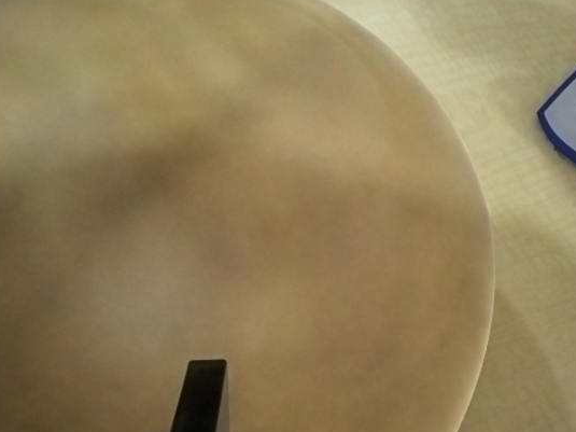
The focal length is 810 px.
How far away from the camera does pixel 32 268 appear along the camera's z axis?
0.222m

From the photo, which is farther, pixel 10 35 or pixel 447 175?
pixel 447 175

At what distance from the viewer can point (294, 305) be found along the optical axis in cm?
23.2

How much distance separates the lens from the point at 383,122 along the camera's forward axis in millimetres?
272

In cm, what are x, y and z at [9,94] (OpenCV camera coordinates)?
(-8.4, -3.7, 24.5)

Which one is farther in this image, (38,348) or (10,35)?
(10,35)

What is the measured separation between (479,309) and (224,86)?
0.118 m

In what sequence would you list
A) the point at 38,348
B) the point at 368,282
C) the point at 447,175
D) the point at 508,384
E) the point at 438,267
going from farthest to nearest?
the point at 508,384, the point at 447,175, the point at 438,267, the point at 368,282, the point at 38,348

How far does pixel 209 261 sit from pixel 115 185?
0.034m

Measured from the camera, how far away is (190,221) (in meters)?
0.228

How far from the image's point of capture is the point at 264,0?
0.288 m

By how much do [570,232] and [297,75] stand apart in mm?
256

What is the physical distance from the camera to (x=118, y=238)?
0.735ft

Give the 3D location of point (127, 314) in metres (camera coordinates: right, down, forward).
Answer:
(-0.044, 0.027, 0.220)

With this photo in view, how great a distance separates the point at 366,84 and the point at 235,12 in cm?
5.1

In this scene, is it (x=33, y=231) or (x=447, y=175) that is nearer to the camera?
(x=33, y=231)

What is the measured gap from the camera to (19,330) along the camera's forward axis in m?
0.221

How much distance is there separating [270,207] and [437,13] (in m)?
0.351

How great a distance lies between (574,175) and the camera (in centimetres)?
49.4

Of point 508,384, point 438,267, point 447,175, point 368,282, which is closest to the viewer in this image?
point 368,282

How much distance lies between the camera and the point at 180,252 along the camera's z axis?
22.5 centimetres

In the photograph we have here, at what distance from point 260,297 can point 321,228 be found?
2.9 cm

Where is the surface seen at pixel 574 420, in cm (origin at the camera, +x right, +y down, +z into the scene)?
(13.9, 9.9, 38.9)
